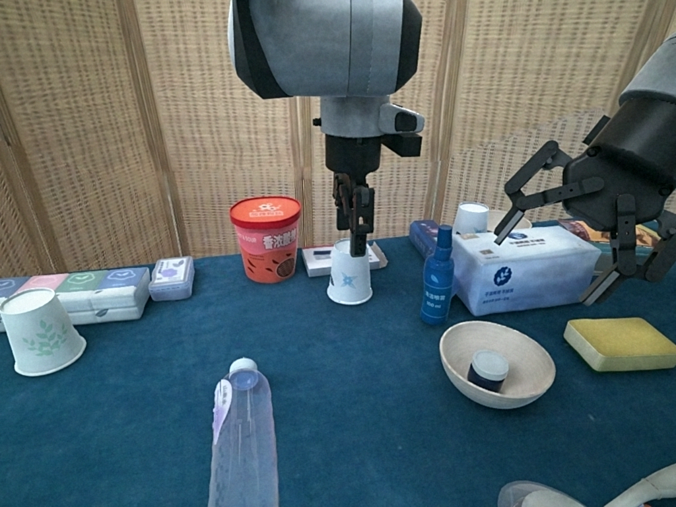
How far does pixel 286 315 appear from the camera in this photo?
0.558m

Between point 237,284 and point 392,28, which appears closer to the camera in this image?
point 392,28

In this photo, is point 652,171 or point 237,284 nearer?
point 652,171

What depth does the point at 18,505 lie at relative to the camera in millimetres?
321

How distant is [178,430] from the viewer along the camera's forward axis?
38.7cm

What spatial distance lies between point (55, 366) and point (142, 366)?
0.102 metres

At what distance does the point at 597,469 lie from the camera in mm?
354

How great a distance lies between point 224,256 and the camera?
718mm

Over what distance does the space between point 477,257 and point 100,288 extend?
0.545 m

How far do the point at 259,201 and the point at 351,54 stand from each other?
0.369 meters

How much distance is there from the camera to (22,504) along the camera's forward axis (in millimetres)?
321

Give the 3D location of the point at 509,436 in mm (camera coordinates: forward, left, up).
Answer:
(384, -178, -189)

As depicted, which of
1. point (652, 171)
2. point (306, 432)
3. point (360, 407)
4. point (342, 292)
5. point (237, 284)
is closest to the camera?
point (652, 171)

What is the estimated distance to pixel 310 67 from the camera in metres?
0.334

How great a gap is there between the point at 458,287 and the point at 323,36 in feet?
1.309

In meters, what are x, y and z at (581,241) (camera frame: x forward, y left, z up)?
(0.585, -0.385, 0.018)

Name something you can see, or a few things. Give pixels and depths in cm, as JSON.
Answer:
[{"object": "clear plastic bottle", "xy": [237, 483], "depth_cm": 28.3}, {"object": "beige bowl", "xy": [530, 374], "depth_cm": 42.9}, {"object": "small blue bottle", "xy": [434, 267], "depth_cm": 49.8}, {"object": "white paper cup", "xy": [354, 280], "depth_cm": 56.8}, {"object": "small purple box", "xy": [168, 276], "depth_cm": 59.2}, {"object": "yellow sponge", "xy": [603, 347], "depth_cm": 45.8}]

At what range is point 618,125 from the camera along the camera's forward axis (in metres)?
0.309
